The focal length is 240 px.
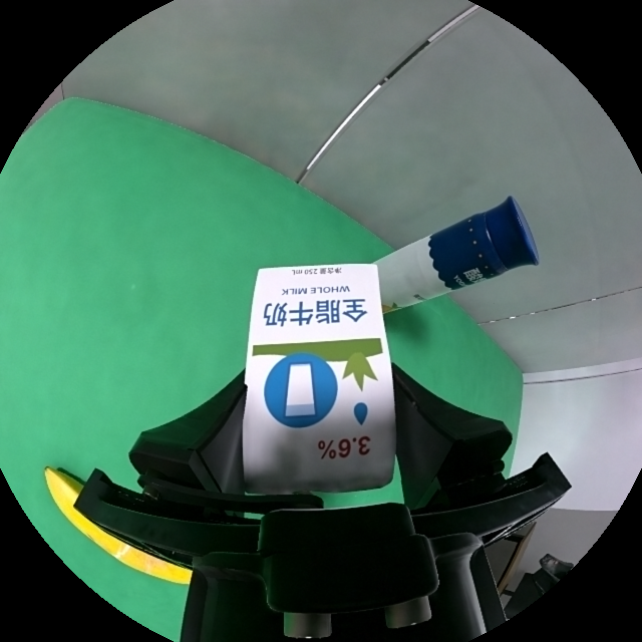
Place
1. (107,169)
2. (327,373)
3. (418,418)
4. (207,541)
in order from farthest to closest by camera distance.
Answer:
(107,169) > (327,373) > (418,418) > (207,541)

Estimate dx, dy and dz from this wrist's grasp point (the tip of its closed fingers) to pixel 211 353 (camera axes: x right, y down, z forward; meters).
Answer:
(-0.082, -0.005, 0.048)

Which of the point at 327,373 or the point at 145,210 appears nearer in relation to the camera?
the point at 327,373

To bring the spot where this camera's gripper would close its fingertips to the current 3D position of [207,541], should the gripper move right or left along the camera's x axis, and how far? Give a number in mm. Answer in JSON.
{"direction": "left", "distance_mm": 20}

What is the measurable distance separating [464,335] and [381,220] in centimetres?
24.3

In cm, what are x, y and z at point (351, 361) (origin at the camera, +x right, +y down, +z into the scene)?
(1.2, 1.6, 9.7)

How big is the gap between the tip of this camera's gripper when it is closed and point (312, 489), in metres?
0.056

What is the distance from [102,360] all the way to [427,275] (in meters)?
0.245

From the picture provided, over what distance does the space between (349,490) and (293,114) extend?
0.262 metres

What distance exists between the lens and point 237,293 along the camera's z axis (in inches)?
7.36

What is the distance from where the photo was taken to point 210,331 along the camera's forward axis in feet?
0.560

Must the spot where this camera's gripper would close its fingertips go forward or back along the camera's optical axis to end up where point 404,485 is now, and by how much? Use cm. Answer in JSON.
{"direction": "back", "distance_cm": 4.1}

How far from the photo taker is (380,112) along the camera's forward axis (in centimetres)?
14.1

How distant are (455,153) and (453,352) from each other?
276 millimetres

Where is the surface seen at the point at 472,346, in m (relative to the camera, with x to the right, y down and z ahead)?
(0.268, 0.045, 0.370)

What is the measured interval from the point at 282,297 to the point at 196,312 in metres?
0.093

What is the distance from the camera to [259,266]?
19.9cm

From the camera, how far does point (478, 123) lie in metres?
0.116

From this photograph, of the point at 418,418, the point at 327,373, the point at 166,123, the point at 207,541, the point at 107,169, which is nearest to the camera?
the point at 207,541

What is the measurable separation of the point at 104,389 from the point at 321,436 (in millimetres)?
159

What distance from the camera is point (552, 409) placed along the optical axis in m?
0.484

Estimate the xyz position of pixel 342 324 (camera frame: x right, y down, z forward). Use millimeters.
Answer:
(9, 2, 105)

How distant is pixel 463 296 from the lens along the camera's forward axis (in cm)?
34.0

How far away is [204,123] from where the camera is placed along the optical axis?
0.175 metres

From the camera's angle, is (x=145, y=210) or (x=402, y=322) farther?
(x=402, y=322)

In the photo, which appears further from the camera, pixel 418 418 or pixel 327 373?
pixel 327 373

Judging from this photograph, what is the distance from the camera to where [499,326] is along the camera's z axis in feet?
1.248
